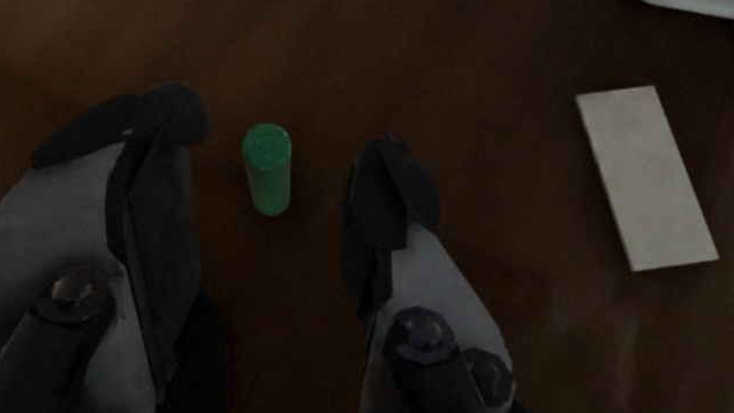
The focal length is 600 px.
Horizontally, the spot at pixel column 608, row 20 is offset from the gripper to the right.
The remaining forward travel before the fingers are even with the spot at pixel column 608, row 20 is 7.1 centimeters.
Measured left/right from the fingertips, the spot at pixel column 313, row 203 sits 0.9 centimeters right.
Moving straight along its axis, the tool tip reaches the level of the spot at pixel column 313, row 203 after 1.8 centimeters.
